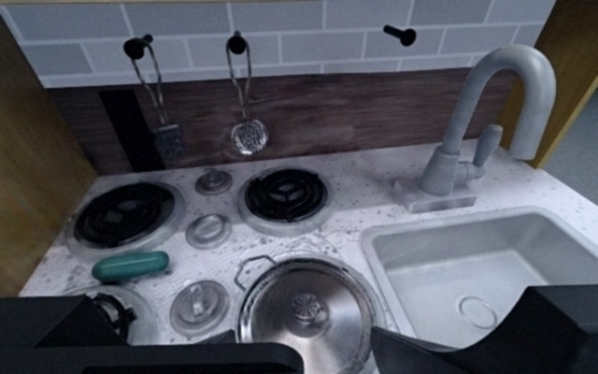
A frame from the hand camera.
depth check: the stove knob near (202, 301) vs the silver metal pot near (372, 318), which is farther
The stove knob is the farther one.
Guess how far the green zucchini near (119, 272) is from the lens.
10 in from the camera.
How far do you reckon the tap spout near (540, 90) is from the hanging skimmer ladle near (262, 129)?
Around 11 in, point to point.
Please tell me the depth of the grey slotted turner near (168, 128) as seen from the camera.
It's about 14 in away.
Compute the depth of the hanging skimmer ladle near (262, 129) in camera coordinates.
About 14 in.
What distance is the surface at (296, 323) from the camera at?
Looks like 8 in.
Compute the depth difference, the surface at (476, 97) minus the tap spout near (540, 90).
Around 3 in, I think.
